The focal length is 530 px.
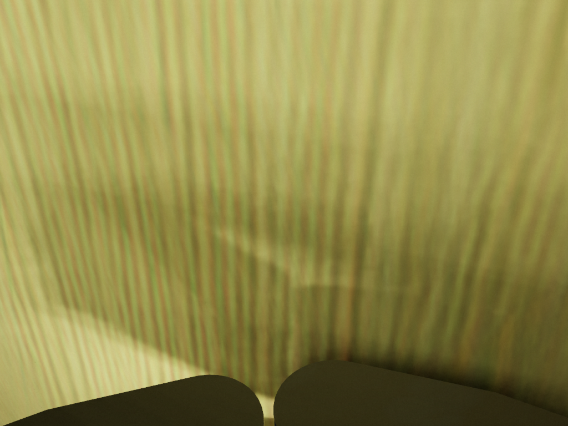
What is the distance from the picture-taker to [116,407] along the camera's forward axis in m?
0.109

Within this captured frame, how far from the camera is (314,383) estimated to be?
112 millimetres

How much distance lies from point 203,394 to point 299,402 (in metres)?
0.020

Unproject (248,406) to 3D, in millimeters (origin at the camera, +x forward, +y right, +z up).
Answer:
(108, -7, -39)

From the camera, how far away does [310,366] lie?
11.6 cm

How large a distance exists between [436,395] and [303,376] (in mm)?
27

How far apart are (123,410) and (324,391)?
0.136 feet

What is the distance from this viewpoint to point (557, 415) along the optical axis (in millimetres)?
102

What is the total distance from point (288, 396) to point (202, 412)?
0.058ft

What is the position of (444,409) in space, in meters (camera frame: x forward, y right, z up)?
(0.105, 0.031, -0.039)

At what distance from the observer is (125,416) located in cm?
10.7

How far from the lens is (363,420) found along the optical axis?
0.104 meters

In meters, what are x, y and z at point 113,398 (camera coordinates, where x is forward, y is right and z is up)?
(0.111, -0.036, -0.039)

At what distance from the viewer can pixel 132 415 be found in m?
0.107

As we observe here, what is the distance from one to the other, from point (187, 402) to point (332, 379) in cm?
3.0

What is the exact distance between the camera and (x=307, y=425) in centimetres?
10.3

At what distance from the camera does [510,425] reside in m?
0.101
